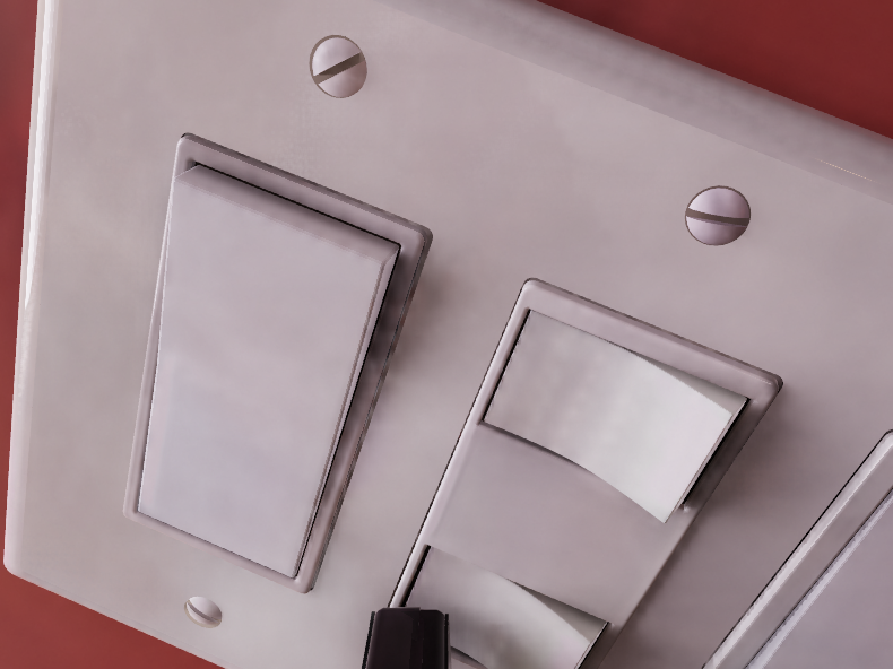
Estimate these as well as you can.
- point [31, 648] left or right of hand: left
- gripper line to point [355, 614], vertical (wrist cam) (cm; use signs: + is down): -0.5
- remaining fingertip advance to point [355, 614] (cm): 0.6
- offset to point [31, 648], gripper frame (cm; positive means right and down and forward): -8.2, 2.2, 4.1
